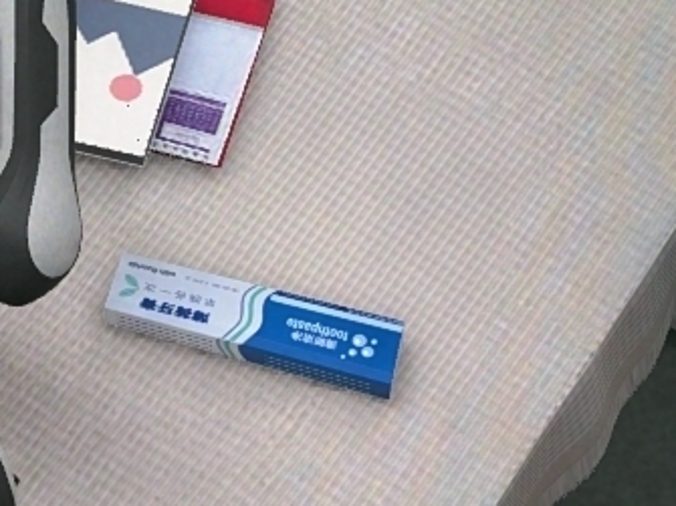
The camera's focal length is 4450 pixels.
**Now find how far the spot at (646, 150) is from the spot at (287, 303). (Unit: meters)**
Somewhere around 0.33 meters.

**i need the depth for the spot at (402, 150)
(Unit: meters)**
Around 3.52 meters.

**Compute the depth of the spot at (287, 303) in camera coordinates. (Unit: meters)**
About 3.41 meters from the camera.

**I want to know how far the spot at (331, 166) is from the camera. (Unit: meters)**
Depth: 3.51 meters.

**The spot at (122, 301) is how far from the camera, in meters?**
Somewhere near 3.41 meters.

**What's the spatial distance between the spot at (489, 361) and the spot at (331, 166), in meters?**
Approximately 0.21 meters.

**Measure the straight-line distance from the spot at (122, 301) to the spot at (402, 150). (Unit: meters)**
Close to 0.27 meters.

